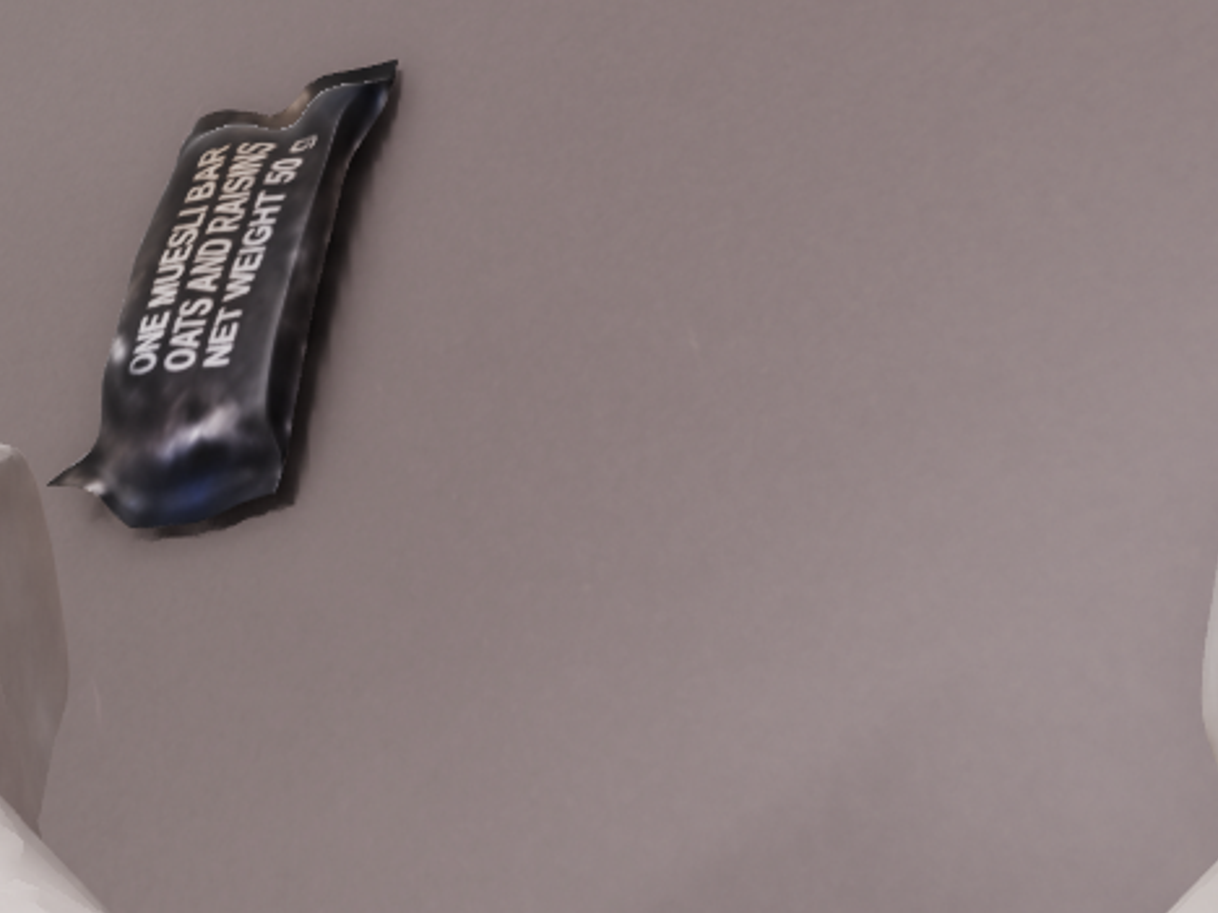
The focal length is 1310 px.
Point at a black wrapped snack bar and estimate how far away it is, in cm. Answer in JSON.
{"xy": [178, 347], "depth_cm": 29.5}
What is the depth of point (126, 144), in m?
0.369
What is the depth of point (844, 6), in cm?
26.3
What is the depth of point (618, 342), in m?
0.255
